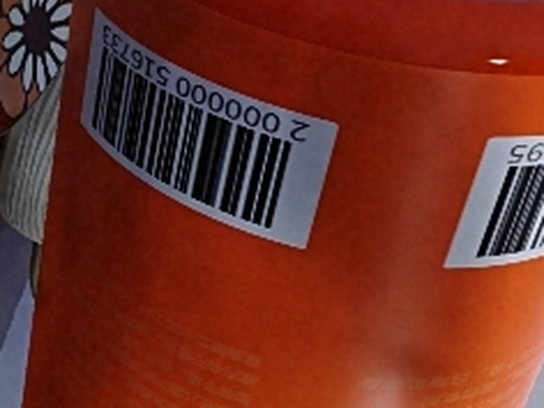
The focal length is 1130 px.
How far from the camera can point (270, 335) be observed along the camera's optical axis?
0.097 metres

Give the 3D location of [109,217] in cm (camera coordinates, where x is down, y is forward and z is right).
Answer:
(0.1, 10.0, -1.4)

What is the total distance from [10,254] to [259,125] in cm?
41.2

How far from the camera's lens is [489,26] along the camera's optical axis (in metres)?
0.084

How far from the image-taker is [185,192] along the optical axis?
93mm

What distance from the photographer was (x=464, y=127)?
8.6 cm

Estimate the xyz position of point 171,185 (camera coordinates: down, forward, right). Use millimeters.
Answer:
(-1, 93, -8)

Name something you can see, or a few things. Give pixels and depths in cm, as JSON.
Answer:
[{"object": "orange bottle", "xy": [220, 340], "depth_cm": 9.8}]

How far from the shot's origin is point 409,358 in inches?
3.89

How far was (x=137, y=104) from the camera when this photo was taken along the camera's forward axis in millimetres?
93

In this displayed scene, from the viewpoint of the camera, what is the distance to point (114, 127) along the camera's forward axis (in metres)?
0.096

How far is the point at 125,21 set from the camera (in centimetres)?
9.1

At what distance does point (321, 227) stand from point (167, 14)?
0.020 meters

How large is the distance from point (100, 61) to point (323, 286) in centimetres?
2.6
